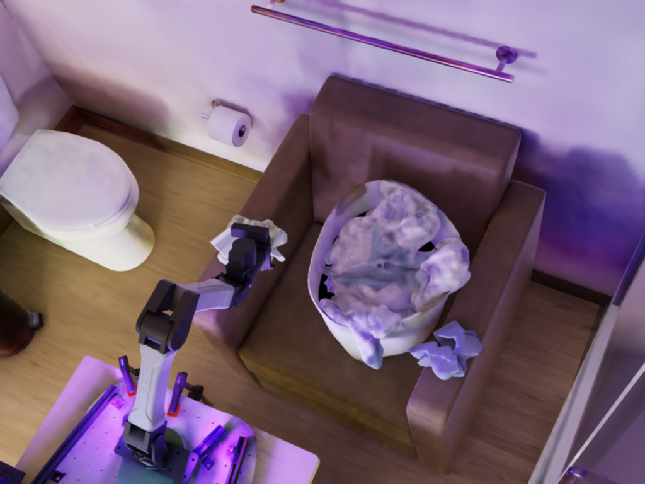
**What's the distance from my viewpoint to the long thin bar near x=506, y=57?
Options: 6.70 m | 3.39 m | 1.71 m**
1.71 m

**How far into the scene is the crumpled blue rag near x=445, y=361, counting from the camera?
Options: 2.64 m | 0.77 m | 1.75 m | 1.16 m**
1.75 m

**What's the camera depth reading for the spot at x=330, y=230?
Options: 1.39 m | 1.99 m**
1.99 m

